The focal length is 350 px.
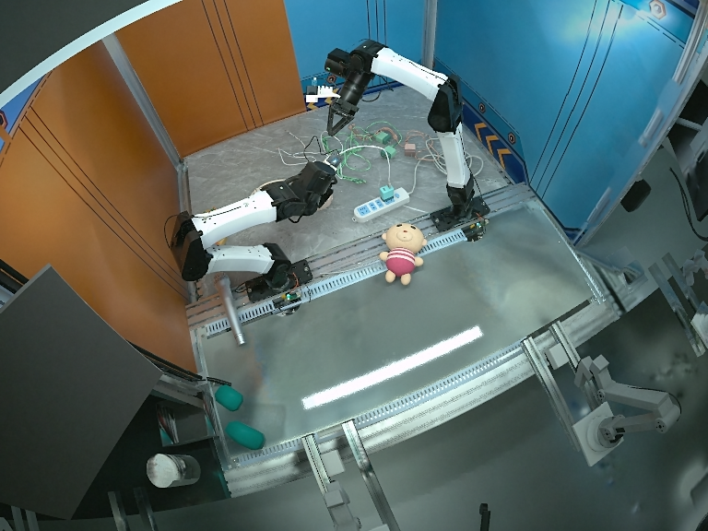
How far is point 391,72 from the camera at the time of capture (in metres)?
0.756

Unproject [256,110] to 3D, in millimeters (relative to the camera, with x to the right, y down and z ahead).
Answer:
(-414, -661, 1355)

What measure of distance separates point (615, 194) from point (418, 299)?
645 millimetres

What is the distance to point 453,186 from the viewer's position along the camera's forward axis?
0.965 metres

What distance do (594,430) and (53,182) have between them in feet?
4.406

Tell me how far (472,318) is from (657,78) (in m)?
0.793

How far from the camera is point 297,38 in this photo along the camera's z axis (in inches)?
45.01

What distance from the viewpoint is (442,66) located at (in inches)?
52.98

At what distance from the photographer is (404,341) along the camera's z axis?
36.13 inches

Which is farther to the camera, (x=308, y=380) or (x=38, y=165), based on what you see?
(x=308, y=380)

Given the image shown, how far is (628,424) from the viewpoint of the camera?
1.827ft

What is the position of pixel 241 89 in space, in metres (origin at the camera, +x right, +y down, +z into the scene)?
(-0.452, -0.709, 1.245)

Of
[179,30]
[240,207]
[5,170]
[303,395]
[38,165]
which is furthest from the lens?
[179,30]

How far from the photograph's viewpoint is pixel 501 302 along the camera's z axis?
946 mm

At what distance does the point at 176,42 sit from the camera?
957mm

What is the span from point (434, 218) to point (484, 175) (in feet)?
0.966

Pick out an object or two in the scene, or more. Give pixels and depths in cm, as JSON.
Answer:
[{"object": "white power strip", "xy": [361, 210], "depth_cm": 109.5}, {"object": "plush cartoon doll", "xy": [400, 247], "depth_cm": 97.9}]

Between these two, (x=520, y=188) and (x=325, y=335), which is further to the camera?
(x=520, y=188)
